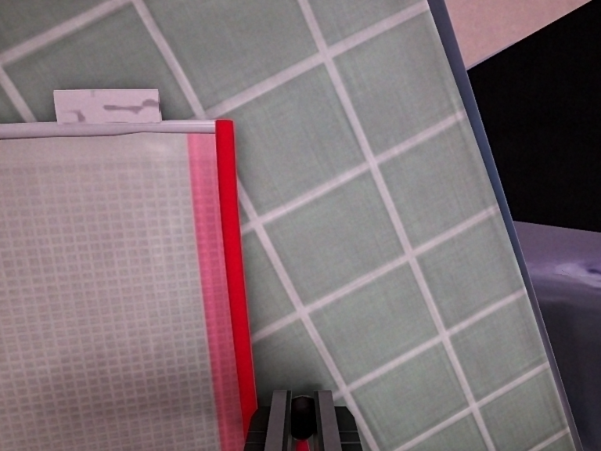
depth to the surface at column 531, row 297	12.5 cm
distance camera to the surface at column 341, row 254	10.8 cm
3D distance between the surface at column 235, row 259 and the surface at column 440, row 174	8.4 cm
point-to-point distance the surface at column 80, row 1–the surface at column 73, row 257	7.8 cm
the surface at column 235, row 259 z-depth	9.5 cm
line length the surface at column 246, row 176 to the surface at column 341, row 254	4.6 cm
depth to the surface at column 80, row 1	8.5 cm
